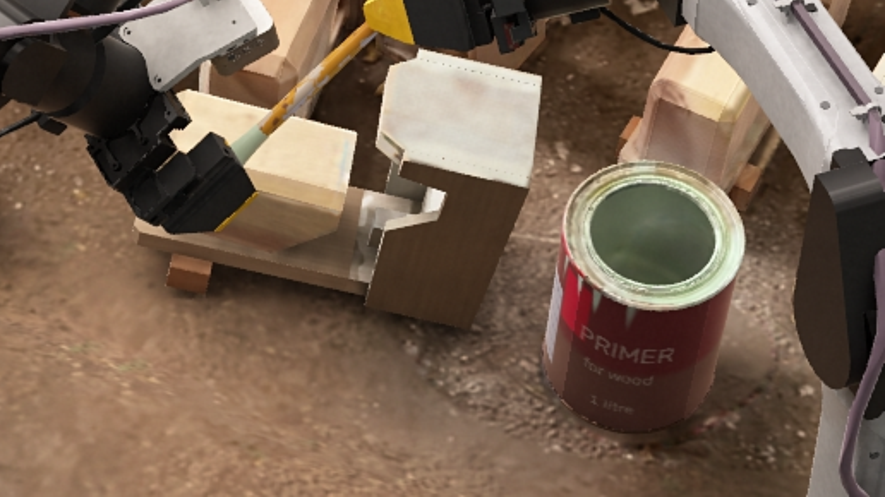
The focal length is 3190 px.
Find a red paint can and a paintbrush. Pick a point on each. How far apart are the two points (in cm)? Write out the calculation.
Red paint can: pixel (671, 305), depth ~ 203.1 cm
Paintbrush: pixel (319, 72), depth ~ 192.6 cm
Offset across the image ~ 26.8 cm
Depth offset = 203.1 - 192.6 = 10.5 cm
Distance = sqrt(offset across the image**2 + depth offset**2) = sqrt(26.8**2 + 10.5**2) = 28.8 cm
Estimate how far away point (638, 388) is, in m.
2.10
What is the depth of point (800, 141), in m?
1.70
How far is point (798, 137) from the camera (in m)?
1.70
